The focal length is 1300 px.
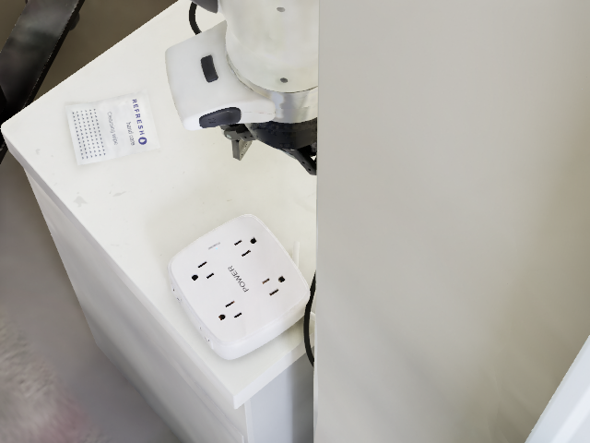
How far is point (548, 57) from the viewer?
44.2 centimetres

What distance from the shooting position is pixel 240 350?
114.5 cm

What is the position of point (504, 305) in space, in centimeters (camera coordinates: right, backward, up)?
(10.0, -62.2, -4.0)

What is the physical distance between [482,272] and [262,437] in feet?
2.585

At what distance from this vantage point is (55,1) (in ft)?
6.402

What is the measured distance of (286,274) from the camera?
45.40 inches

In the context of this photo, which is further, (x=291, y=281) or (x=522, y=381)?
(x=291, y=281)

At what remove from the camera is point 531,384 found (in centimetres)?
66.2

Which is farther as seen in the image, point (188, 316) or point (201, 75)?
point (188, 316)

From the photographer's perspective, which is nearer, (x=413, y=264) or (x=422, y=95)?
(x=422, y=95)

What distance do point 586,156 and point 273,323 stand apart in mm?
693

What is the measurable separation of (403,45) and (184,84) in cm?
42.0

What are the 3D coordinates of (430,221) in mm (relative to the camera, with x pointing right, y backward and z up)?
(65, -632, 0)

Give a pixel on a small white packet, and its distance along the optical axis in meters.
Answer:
[123, 133], 1.251 meters

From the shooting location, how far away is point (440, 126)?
0.551 m

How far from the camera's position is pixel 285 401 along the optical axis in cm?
132.2

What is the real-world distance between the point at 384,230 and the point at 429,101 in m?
0.161

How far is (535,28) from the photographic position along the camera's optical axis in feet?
1.432
